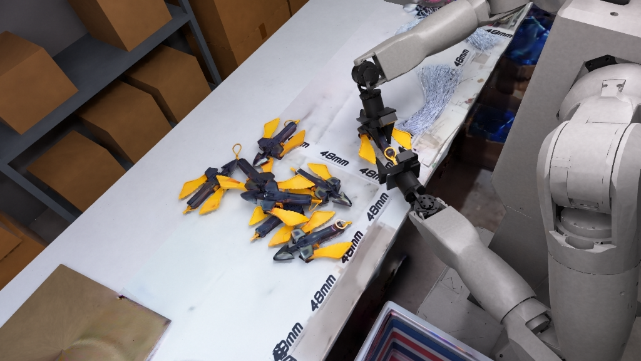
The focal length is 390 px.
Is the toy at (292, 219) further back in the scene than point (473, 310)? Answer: no
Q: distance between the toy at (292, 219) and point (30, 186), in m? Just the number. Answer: 1.33
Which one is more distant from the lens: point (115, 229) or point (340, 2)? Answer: point (340, 2)
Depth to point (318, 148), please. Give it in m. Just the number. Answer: 1.31
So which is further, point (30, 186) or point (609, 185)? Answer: point (30, 186)
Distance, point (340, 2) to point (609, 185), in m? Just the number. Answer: 1.60
